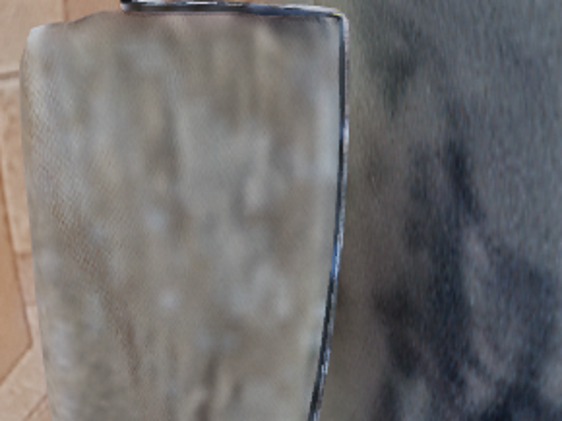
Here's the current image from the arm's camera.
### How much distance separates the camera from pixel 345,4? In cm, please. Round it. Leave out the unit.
13

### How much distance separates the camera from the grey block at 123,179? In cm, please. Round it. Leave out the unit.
5

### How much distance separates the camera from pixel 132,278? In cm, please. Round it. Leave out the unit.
6

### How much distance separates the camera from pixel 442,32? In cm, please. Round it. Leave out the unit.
9

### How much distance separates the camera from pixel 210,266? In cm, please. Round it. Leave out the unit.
6

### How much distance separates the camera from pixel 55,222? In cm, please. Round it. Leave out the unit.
6

